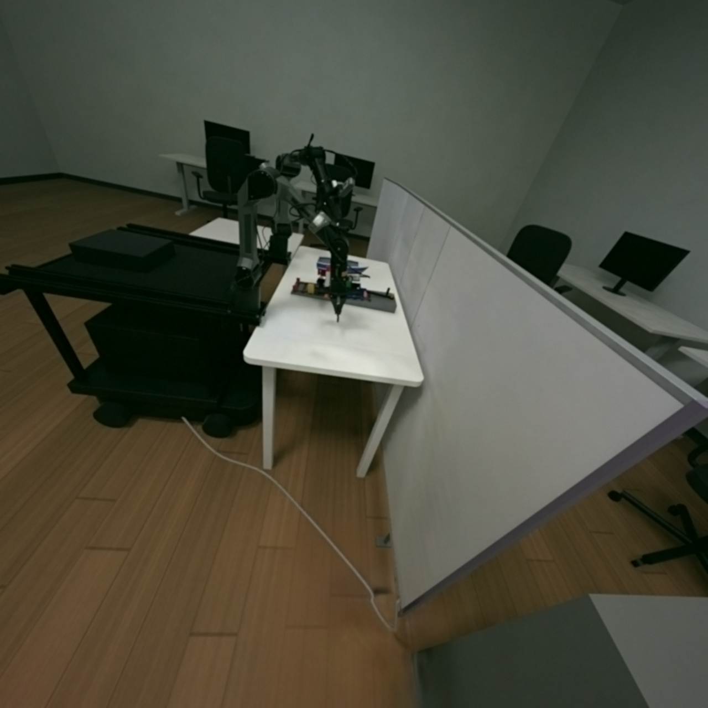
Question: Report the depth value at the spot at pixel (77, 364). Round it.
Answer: I'd say 46 inches.

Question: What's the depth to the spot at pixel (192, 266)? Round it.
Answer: It's about 47 inches away.

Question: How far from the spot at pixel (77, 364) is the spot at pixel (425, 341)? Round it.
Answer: Estimated: 59 inches.

